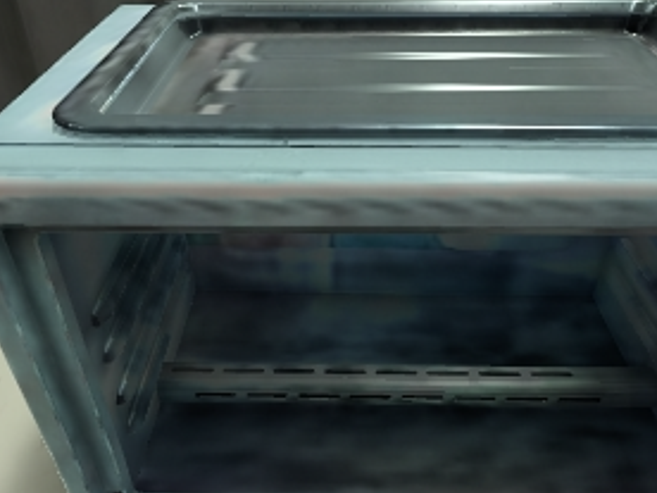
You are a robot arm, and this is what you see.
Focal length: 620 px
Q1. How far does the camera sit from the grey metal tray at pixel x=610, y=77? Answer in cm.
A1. 24.4

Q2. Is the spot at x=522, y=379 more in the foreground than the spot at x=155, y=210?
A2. No.

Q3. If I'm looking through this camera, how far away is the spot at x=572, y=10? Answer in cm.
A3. 29.8

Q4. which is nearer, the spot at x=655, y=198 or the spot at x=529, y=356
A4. spot at x=655, y=198

